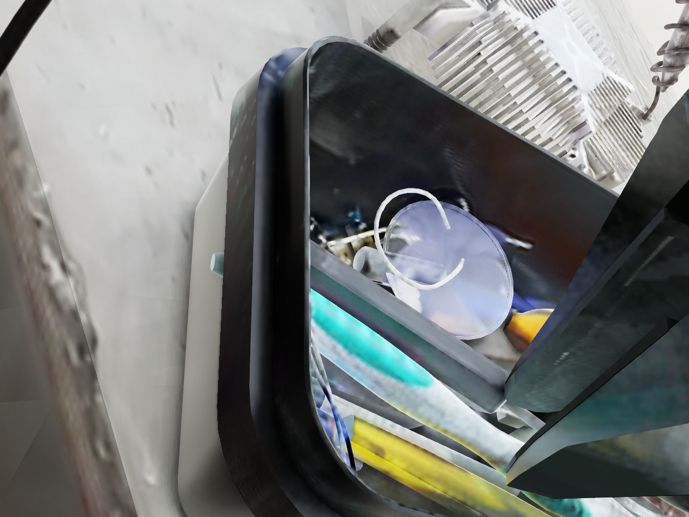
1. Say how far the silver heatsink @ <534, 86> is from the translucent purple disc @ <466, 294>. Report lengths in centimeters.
~8.8 centimetres
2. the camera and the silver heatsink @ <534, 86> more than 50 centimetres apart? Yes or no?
no
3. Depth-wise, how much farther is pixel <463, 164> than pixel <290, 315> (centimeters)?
~8.2 centimetres
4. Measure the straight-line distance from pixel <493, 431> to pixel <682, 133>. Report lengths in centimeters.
~8.1 centimetres
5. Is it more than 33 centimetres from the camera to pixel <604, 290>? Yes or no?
no
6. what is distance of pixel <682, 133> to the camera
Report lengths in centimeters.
~19.1 centimetres
